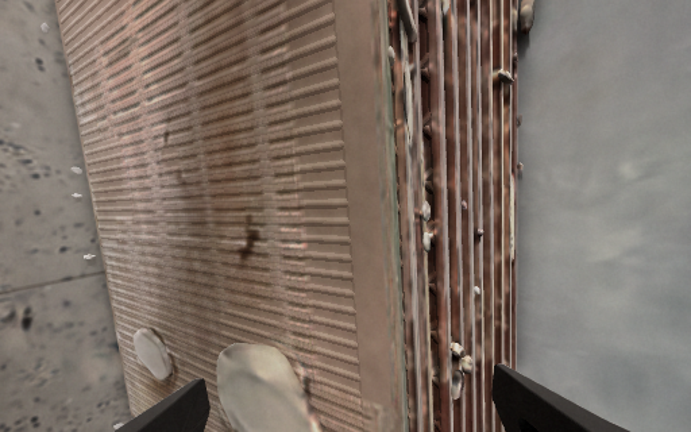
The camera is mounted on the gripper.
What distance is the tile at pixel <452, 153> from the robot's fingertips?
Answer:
9.6 cm
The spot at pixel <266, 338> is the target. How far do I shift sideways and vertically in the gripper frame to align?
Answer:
left: 4.0 cm and down: 1.2 cm
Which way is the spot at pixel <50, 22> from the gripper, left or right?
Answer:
left
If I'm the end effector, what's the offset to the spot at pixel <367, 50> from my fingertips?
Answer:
right: 0.6 cm, up: 11.1 cm and forward: 2.3 cm
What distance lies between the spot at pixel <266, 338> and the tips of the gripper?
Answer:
5.9 cm
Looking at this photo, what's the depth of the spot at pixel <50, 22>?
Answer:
20.3 cm
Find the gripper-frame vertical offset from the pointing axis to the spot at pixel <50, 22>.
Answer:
up: 16.8 cm
